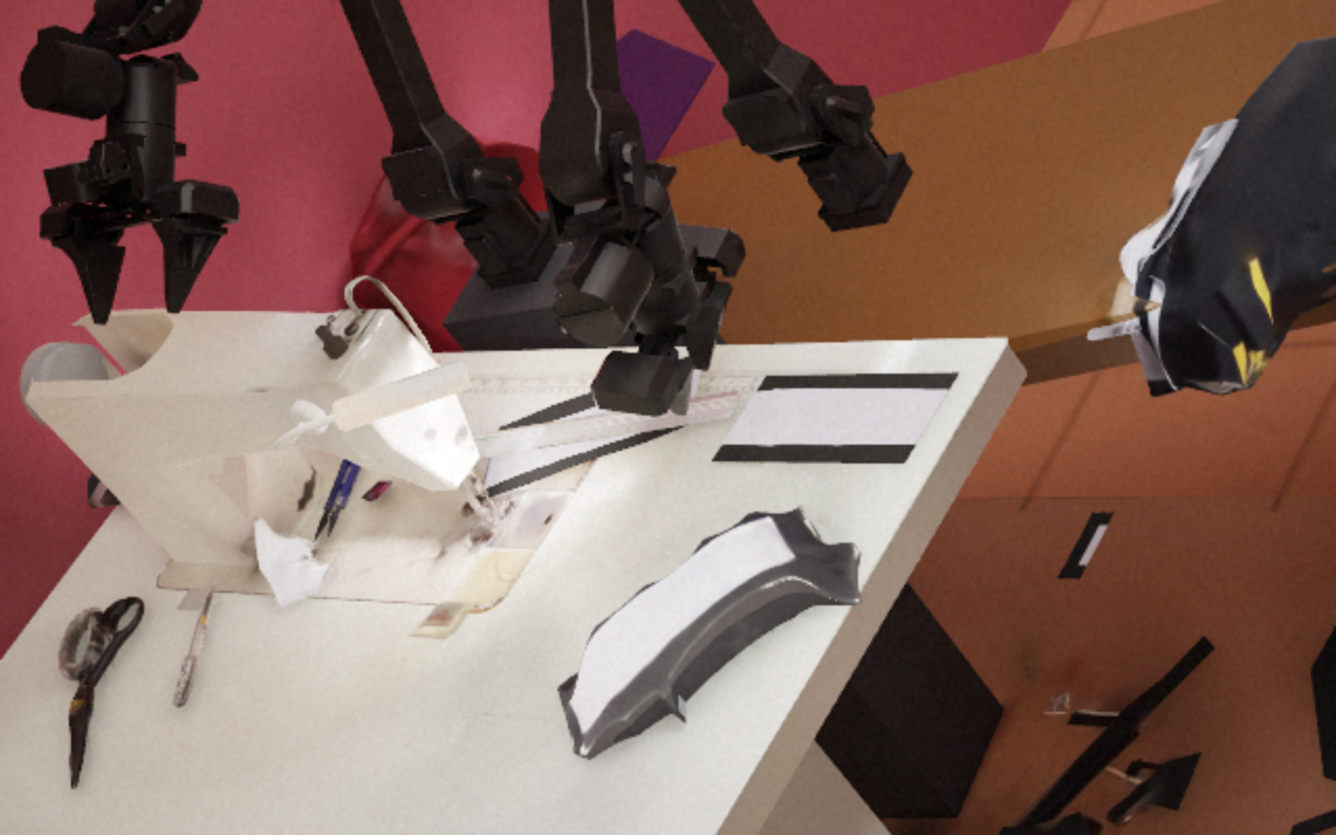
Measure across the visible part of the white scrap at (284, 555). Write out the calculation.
Actual span ≈ 5.0 cm
Endpoints: (259, 569), (310, 541)
Apparent span = √((310 − 259)² + (569 − 541)²) = 58 px
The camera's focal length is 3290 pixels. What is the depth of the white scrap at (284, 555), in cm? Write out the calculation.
Distance from the camera = focal length × actual span ÷ apparent span = 3290 × 5.0 ÷ 58 = 283.6 cm
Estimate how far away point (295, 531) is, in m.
2.901
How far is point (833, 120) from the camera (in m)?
2.656
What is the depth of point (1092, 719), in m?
3.304
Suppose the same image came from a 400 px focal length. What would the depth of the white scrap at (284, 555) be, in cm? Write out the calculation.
Distance from the camera = focal length × actual span ÷ apparent span = 400 × 5.0 ÷ 58 = 34.5 cm
